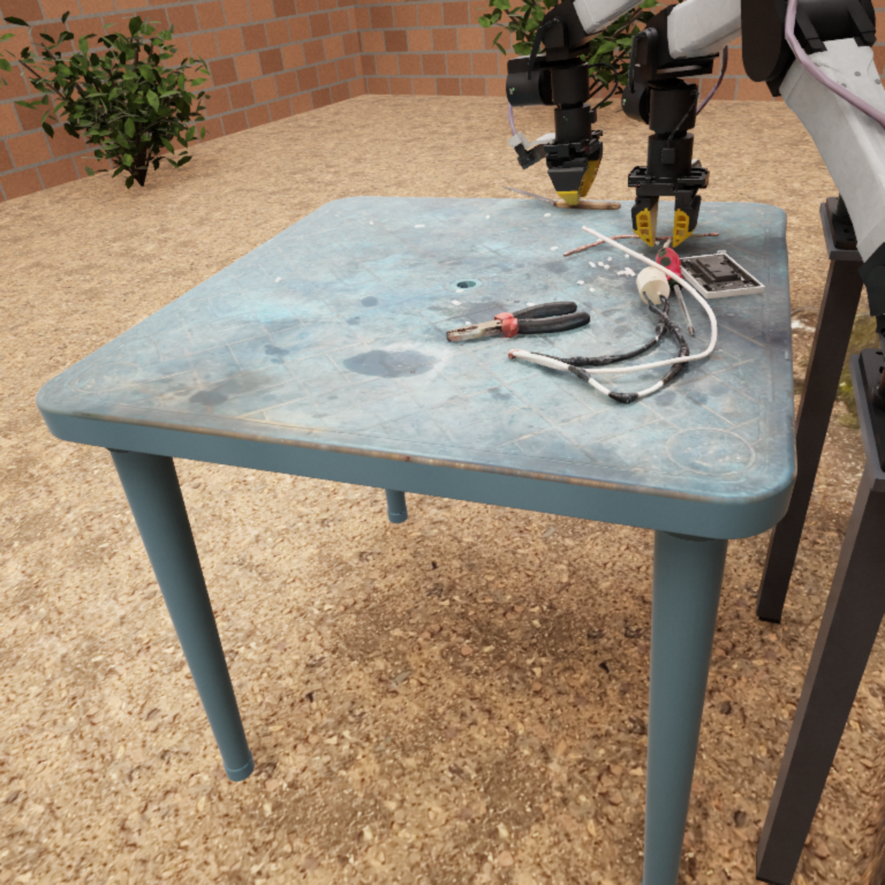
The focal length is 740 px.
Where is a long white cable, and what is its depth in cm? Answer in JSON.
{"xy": [638, 367], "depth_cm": 72.7}
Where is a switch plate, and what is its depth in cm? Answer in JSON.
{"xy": [696, 271], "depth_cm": 95.4}
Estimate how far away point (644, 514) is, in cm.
61.1
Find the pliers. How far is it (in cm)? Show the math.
Location: (546, 312)
Opposite edges: (458, 328), (588, 313)
Span in pixels = √((588 - 458)² + (328 - 313)²) = 131 px
Actual span ≈ 15.0 cm
Depth = focal length × actual span / span in pixels = 740 × 15.0 / 131 = 84.7 cm
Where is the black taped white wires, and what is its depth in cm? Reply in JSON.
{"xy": [580, 362], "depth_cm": 77.0}
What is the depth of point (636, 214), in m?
0.997
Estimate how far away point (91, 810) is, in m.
1.213
